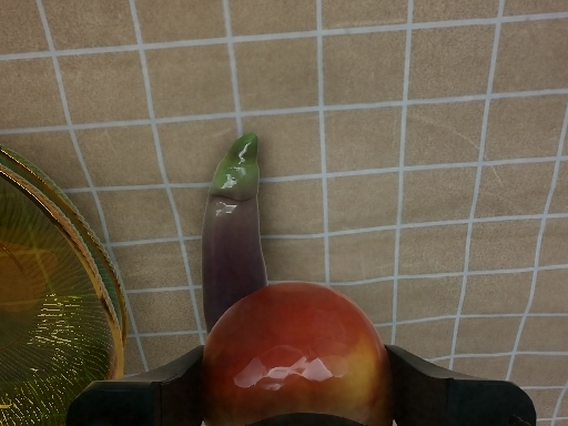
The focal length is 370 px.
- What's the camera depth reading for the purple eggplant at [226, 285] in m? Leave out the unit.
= 0.214
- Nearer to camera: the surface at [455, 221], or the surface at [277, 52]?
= surface at [277, 52]
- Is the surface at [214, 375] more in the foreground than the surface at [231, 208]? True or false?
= true
